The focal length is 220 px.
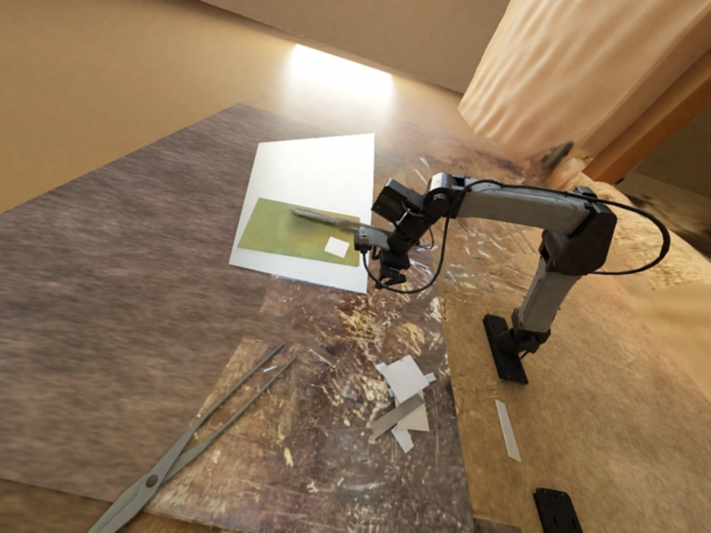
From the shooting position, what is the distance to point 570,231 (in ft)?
1.164

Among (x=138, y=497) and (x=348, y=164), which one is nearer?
(x=138, y=497)

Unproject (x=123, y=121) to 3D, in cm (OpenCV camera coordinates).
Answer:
(-102.2, -64.0, 96.0)

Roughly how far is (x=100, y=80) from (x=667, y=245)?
218.9 cm

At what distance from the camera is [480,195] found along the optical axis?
36.4 cm

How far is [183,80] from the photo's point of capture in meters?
1.418

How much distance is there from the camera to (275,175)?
0.951 meters

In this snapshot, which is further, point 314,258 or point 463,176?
point 314,258

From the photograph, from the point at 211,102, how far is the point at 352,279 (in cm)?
147.2

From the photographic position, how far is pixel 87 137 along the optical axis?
833mm

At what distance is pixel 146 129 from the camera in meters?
0.963

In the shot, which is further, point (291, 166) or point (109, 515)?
point (291, 166)

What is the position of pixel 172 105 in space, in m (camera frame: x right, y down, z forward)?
(-0.977, -0.862, 1.166)

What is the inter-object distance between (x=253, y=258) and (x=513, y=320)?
2.440 feet

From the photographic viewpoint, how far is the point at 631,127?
1.075m

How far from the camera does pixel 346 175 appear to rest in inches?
43.22

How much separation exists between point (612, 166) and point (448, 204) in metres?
1.442
